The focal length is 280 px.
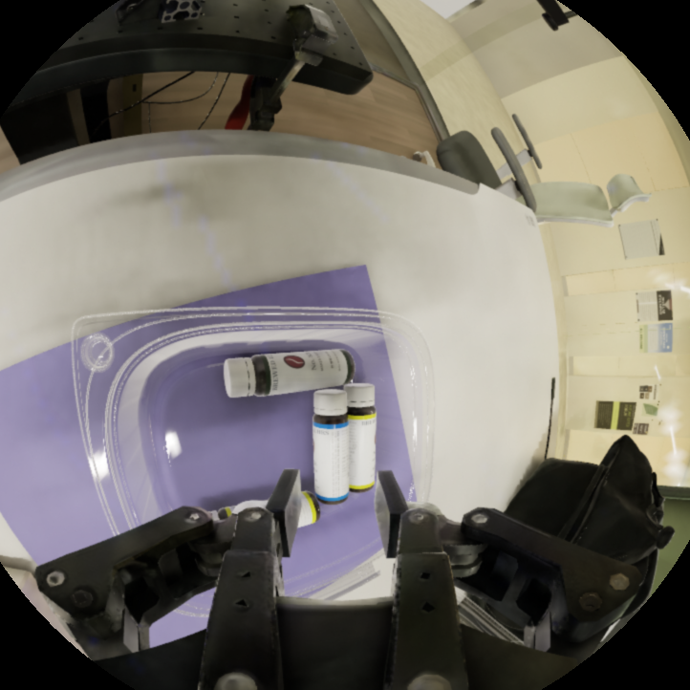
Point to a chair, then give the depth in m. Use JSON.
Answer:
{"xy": [573, 203], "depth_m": 0.832}

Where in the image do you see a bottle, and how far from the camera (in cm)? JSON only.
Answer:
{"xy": [324, 441], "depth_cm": 16.6}

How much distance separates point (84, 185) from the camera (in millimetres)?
97

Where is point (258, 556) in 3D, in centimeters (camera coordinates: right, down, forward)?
(-1.9, 4.7, 4.7)

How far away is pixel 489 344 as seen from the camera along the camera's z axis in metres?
0.335

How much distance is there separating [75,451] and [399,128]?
193.6cm

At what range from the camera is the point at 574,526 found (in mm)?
299

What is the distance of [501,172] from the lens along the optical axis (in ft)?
3.813

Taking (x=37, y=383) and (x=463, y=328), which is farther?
(x=463, y=328)

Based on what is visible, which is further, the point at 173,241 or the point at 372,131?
the point at 372,131

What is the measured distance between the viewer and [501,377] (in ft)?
1.173

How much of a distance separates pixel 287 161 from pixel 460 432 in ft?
1.055

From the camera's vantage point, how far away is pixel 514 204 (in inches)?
17.73

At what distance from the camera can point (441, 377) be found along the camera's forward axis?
0.270m

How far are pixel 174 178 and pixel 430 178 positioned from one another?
10.72 inches

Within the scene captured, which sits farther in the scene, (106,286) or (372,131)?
(372,131)

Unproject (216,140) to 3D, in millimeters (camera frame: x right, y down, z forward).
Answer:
(-91, -146, 147)

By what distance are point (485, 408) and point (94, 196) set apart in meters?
0.441

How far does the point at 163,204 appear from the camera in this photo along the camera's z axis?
130mm
